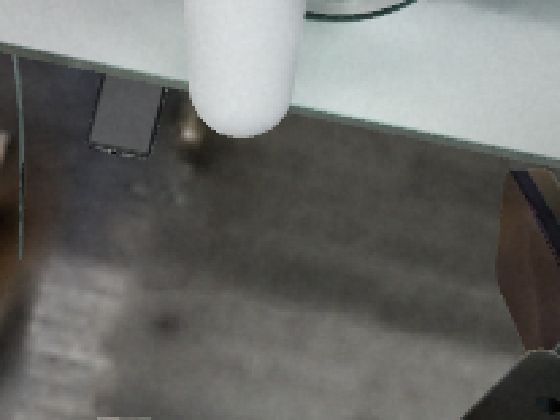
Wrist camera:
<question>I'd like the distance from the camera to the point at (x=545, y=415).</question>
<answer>approx. 9.3 centimeters</answer>
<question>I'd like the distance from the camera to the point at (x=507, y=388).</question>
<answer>approx. 9.7 centimeters</answer>
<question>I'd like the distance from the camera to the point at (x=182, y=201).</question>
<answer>approx. 106.1 centimeters</answer>
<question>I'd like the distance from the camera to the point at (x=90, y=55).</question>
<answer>approx. 31.4 centimeters</answer>
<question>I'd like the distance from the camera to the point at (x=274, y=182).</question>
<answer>approx. 107.3 centimeters</answer>
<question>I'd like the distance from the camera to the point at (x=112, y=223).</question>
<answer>approx. 105.2 centimeters</answer>
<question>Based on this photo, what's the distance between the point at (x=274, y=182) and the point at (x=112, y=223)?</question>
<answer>approx. 18.3 centimeters</answer>
